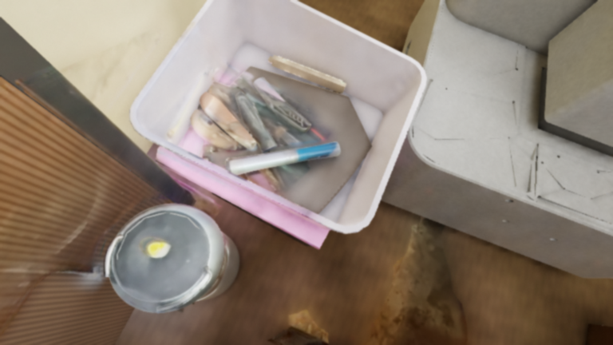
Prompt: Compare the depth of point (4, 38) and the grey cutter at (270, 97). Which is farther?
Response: The grey cutter at (270, 97)

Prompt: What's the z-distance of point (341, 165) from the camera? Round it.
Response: Approx. 17in

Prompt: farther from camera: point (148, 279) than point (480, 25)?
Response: No

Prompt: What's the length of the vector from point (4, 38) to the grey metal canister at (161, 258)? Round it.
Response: Approx. 9in

